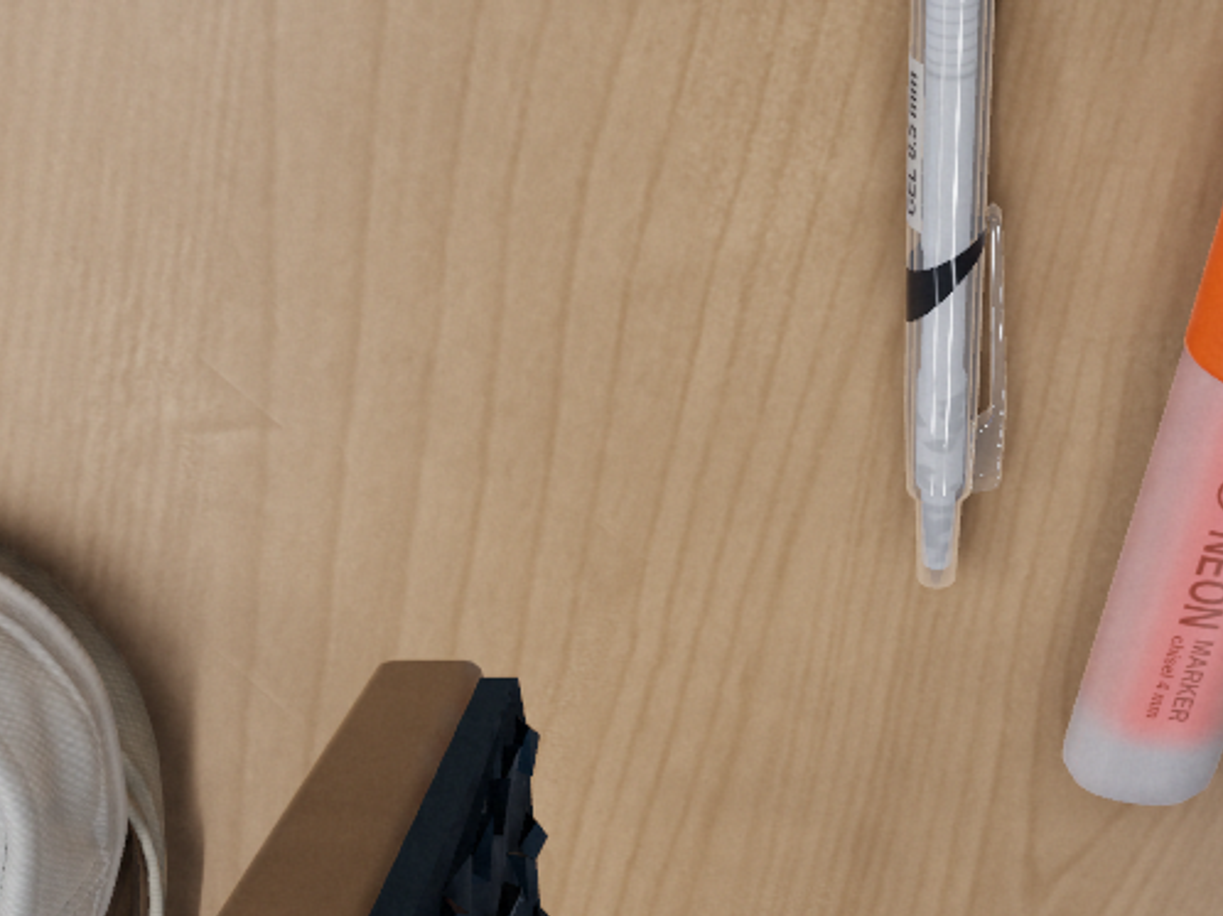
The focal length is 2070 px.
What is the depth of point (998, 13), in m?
0.253
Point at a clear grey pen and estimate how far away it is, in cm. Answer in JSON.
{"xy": [939, 234], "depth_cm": 26.0}
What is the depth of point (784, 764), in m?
0.331
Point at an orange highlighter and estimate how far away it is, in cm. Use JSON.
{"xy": [1211, 516], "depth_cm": 28.3}
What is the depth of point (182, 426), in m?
0.290
